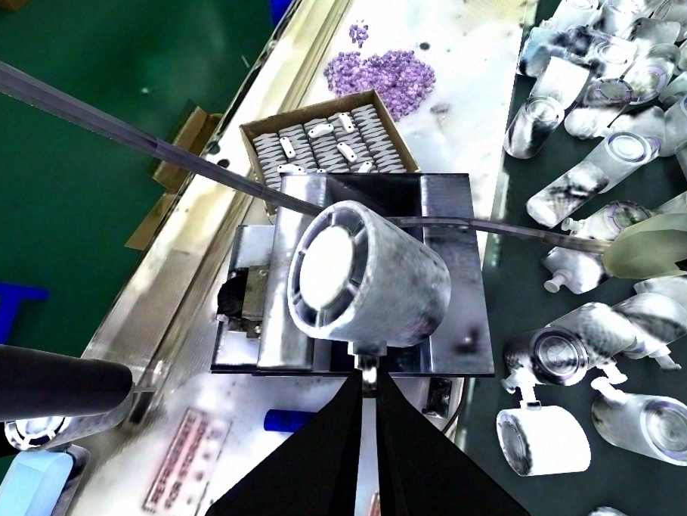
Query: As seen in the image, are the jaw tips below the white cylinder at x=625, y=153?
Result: Yes.
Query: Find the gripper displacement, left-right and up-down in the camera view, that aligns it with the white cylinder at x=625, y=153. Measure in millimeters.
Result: Right by 303 mm / up by 113 mm.
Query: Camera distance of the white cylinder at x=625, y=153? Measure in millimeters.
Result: 304 mm.
